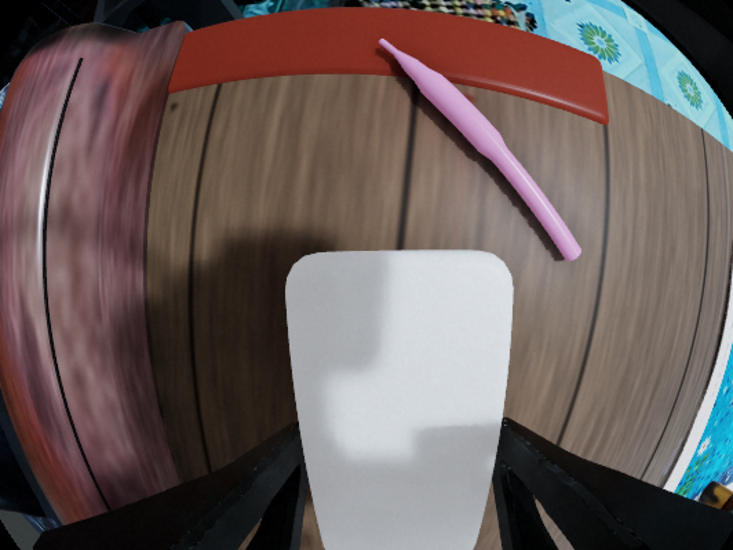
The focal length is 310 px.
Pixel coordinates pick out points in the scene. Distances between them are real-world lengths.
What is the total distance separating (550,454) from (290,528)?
0.229 ft

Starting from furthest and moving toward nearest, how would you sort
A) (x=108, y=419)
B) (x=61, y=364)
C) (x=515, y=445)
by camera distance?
(x=108, y=419), (x=61, y=364), (x=515, y=445)

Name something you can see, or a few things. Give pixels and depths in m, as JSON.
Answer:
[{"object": "pink pen", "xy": [477, 121], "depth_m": 0.098}, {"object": "white power bank", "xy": [380, 452], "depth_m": 0.076}]

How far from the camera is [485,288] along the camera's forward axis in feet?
0.232

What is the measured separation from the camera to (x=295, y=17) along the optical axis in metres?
0.109

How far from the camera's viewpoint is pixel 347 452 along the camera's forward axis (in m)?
0.077

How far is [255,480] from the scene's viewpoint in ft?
0.161

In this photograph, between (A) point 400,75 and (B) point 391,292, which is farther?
(A) point 400,75

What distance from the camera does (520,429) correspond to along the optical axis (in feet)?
0.231

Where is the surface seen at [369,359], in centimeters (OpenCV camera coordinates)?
(0.1, 2.1, 7.4)

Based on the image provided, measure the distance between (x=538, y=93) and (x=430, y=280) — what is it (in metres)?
0.105

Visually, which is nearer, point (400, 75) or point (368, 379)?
point (368, 379)

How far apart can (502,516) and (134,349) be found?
0.178 m

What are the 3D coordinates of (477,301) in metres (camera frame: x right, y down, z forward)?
(0.027, 0.006, 0.071)

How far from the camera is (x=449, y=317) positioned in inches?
2.84

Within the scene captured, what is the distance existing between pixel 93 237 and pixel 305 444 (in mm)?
153

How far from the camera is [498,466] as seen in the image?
0.240ft

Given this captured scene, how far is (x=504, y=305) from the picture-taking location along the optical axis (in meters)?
0.071
